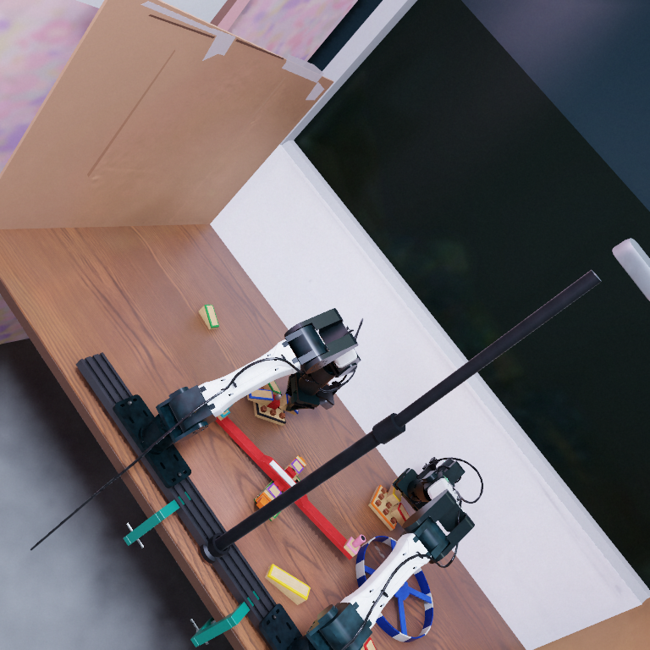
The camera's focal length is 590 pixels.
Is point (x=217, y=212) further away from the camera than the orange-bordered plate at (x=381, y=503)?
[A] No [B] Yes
[B] Yes
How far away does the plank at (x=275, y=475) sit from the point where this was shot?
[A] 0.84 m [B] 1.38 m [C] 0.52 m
[B] 1.38 m
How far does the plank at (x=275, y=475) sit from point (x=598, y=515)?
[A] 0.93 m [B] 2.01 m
[A] 0.93 m
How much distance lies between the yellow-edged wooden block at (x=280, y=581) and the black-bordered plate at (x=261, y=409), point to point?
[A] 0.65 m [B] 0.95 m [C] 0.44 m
[C] 0.44 m
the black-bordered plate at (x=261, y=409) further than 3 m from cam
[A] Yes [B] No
[B] No
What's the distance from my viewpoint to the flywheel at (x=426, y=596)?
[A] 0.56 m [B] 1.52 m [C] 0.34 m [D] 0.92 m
[B] 1.52 m
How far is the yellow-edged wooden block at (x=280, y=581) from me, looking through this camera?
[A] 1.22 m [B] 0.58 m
[A] 1.22 m
